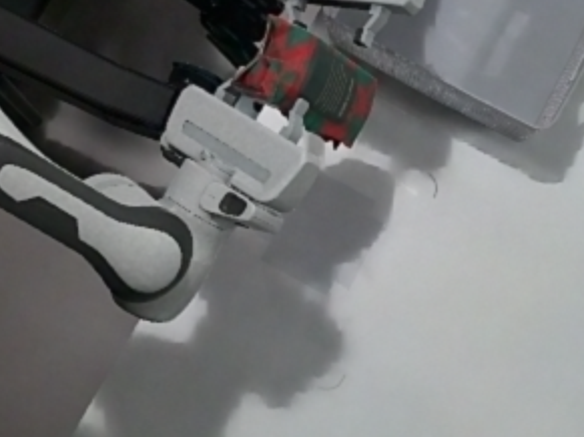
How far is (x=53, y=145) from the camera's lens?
2379 millimetres

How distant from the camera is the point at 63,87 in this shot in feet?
5.984

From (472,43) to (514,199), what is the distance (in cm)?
22.6

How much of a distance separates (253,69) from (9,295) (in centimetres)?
123.7

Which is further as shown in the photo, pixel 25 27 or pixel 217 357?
pixel 25 27

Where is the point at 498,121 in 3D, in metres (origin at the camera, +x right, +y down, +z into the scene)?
(0.274, -0.130, 1.556)

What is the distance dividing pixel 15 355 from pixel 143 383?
2.736 feet

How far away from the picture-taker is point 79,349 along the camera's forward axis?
232.4 centimetres

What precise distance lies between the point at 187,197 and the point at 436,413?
51.0 centimetres

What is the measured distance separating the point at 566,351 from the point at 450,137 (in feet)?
1.064

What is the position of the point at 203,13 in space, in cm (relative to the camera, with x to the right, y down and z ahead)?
(-14.4, -33.5, 187.7)

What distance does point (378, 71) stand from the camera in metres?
1.627

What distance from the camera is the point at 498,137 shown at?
161.6 centimetres

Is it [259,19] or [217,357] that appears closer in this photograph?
[217,357]

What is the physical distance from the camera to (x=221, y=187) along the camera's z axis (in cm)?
125.3

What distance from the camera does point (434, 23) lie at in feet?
5.358

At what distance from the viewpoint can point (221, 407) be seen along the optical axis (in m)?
1.564

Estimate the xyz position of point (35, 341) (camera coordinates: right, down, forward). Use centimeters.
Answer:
(-51.1, 24.5, 232.5)

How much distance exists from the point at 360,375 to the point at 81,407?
90.9 cm

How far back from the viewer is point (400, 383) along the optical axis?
5.150 ft
